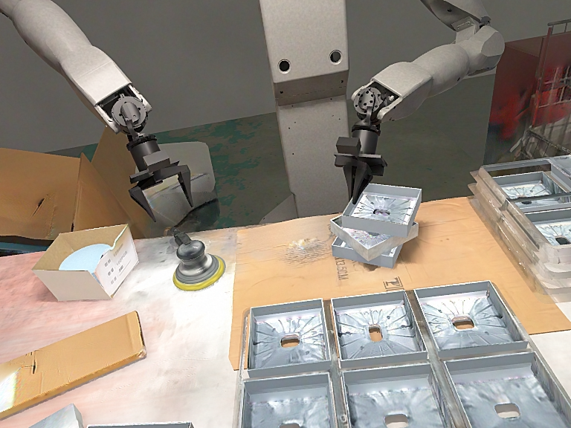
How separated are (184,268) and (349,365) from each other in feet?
1.36

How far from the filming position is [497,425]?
526mm

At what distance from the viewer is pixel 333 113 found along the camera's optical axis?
106.0cm

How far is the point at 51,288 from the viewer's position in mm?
862

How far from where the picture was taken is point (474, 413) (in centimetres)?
54.2

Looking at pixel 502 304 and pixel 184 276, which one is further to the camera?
pixel 184 276

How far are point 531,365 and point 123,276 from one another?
796 millimetres

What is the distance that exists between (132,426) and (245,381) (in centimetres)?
17.3

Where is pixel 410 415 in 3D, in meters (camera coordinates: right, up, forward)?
(0.172, -0.277, 0.553)

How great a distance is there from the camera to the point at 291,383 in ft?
1.99

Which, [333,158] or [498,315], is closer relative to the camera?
[498,315]

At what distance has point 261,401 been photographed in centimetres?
60.1

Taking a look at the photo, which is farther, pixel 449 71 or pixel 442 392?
pixel 449 71

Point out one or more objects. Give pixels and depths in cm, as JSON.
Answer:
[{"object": "flat brown cardboard box", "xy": [128, 342], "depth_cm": 73.4}]

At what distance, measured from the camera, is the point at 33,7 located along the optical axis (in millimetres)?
813

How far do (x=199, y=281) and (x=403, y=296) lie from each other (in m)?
0.41

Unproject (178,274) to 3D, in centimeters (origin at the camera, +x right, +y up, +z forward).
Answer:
(-23.0, -13.0, 86.5)

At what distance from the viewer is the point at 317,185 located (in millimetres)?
1175
